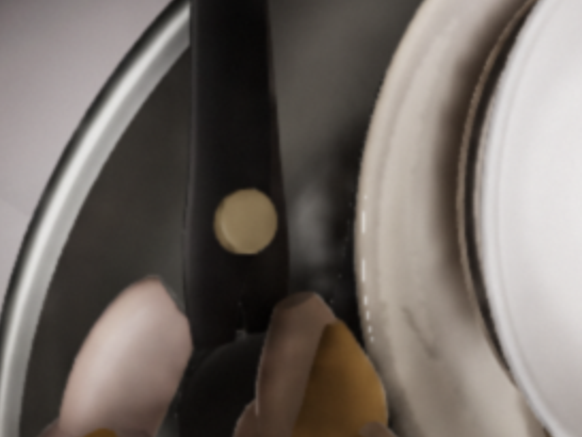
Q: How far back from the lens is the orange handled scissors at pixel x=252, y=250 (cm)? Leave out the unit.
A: 8.6
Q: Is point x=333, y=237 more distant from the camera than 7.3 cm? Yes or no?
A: yes
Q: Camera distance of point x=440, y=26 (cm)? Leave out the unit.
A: 10.6
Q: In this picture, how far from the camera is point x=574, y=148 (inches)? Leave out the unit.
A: 5.4
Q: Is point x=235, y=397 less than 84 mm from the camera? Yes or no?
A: no
